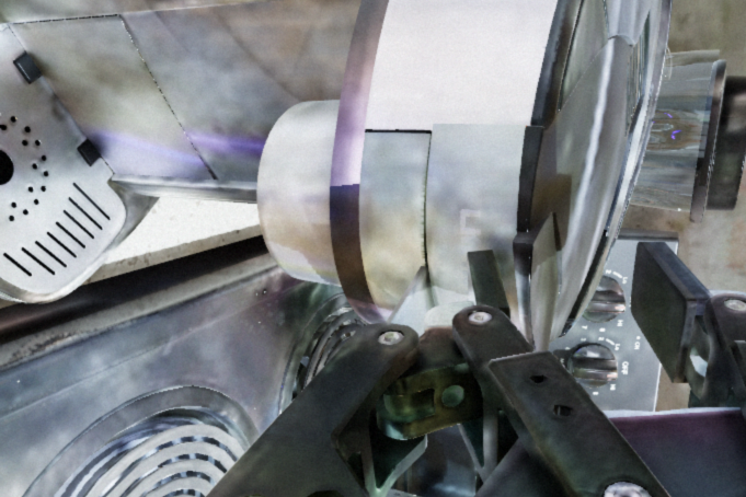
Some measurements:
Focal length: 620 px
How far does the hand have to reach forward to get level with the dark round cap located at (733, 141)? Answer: 0.363 m
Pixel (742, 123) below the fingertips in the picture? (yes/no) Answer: No
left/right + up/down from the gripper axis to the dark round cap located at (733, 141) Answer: 0.221 m right; 0.040 m down
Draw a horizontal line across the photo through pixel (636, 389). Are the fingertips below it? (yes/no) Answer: No
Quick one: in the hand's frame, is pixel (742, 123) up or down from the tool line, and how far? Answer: 0.026 m down
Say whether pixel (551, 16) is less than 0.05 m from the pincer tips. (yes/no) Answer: No
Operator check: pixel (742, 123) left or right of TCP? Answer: Right
